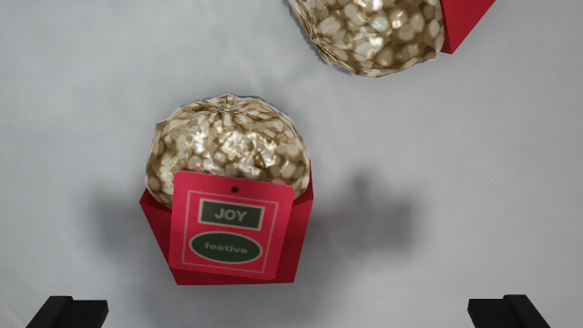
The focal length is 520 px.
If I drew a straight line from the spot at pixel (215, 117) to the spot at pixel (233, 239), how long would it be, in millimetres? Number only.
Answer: 56
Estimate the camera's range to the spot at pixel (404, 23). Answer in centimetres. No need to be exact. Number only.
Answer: 20
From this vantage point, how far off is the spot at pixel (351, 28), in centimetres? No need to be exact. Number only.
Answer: 20
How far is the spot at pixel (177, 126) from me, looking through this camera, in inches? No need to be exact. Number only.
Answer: 8
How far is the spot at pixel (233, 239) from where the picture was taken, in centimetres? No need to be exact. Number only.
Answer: 23
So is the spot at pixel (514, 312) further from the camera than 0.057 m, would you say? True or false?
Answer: true
